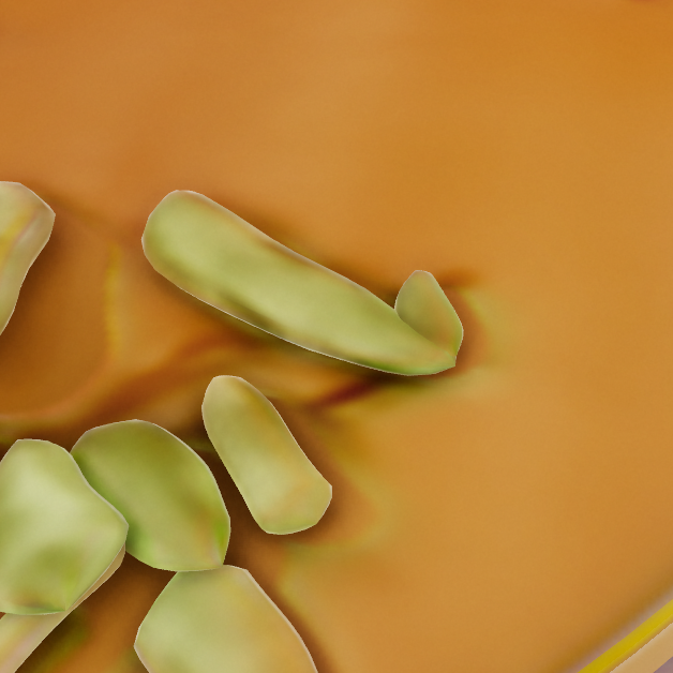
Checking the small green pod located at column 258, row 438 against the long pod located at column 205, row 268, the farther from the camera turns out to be the long pod.
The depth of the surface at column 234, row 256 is 13.4 centimeters.
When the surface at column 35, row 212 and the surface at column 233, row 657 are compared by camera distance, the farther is the surface at column 35, row 212.
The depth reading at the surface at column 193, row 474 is 10.8 centimeters.
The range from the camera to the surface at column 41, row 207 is 14.1 centimeters.
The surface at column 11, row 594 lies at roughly 9.5 centimeters from the camera.
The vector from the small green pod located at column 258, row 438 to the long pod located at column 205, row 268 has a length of 3.1 centimeters.
